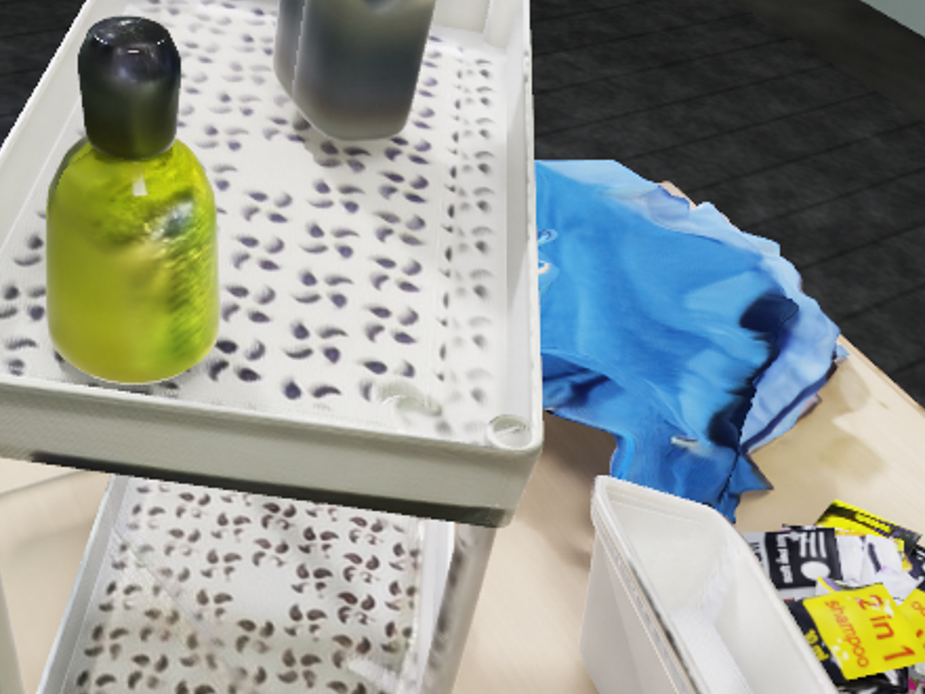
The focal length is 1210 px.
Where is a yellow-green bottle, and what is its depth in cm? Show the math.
Pixel: (158, 257)
Endpoints: (133, 16), (133, 384)
Span in pixels = 384 - 16 = 368 px
Actual span ≈ 10.0 cm
Depth = focal length × actual span / span in pixels = 1210 × 10.0 / 368 = 32.9 cm
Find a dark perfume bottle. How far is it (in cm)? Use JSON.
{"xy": [385, 17], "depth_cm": 40.4}
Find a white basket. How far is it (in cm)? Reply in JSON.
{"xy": [743, 663], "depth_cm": 58.6}
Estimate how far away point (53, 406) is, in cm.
30.7
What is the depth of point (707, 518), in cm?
59.4
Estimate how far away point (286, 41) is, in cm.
44.0
